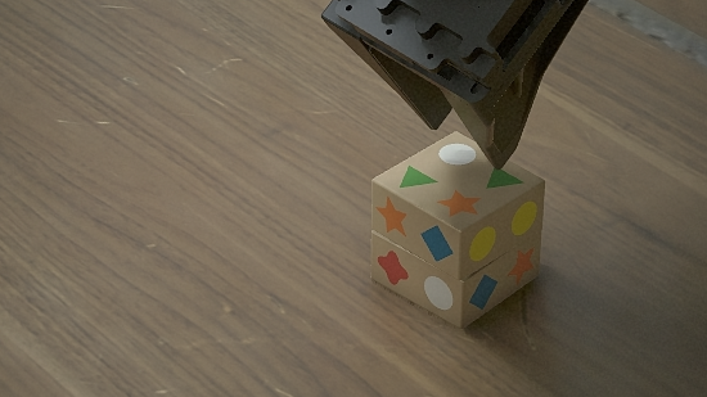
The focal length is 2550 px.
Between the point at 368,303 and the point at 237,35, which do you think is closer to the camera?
the point at 368,303

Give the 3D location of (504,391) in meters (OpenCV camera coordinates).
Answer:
(0.058, 0.074, 0.978)

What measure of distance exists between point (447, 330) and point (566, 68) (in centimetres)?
20.0

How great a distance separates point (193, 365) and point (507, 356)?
122 mm

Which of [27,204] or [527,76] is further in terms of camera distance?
[27,204]

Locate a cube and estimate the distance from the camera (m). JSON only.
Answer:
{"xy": [429, 208], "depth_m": 0.989}

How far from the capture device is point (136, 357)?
99.2 cm

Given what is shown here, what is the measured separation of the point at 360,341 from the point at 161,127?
17.2 cm

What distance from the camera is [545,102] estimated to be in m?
1.140

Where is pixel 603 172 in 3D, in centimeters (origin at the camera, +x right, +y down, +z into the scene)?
(10.7, -1.1, 109.6)

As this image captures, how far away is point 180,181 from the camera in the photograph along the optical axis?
1.088 metres

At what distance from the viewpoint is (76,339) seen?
1.001 m

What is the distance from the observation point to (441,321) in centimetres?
101.2

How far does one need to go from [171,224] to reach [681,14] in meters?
0.285

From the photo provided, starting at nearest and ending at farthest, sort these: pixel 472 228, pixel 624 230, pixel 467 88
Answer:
pixel 467 88
pixel 472 228
pixel 624 230

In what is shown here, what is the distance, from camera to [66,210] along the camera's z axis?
3.514ft

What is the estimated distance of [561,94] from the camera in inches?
45.07

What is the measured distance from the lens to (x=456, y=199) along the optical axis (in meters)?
0.994
